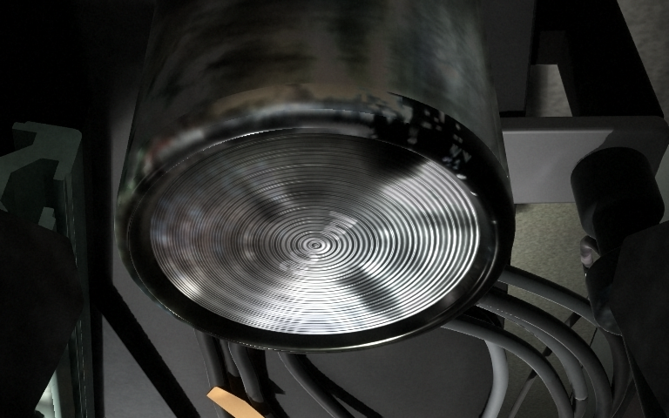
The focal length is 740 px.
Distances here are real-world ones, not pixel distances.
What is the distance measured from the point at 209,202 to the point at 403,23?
0.117 feet

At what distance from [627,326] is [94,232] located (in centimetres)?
16.7

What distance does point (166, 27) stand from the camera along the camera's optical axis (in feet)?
0.36

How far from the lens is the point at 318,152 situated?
9.4 centimetres

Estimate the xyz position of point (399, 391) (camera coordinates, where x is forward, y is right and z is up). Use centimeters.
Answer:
(30.5, 2.7, -7.5)

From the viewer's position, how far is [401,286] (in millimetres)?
118

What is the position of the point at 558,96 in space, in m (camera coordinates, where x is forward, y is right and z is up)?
(1.394, 0.420, 0.211)

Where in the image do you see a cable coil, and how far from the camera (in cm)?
[530, 282], 23.5 cm

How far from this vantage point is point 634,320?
0.10m

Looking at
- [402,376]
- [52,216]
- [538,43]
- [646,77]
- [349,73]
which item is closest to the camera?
[349,73]

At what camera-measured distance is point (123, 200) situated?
99mm

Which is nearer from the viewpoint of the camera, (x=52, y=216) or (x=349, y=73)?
(x=349, y=73)

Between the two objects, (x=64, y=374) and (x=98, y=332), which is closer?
(x=64, y=374)

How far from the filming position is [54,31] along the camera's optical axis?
0.17 m

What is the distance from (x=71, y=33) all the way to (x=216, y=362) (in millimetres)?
133

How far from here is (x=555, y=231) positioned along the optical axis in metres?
1.72

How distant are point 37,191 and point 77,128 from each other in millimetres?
17

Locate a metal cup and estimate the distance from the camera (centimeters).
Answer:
(372,124), 8.7 centimeters

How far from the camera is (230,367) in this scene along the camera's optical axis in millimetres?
273
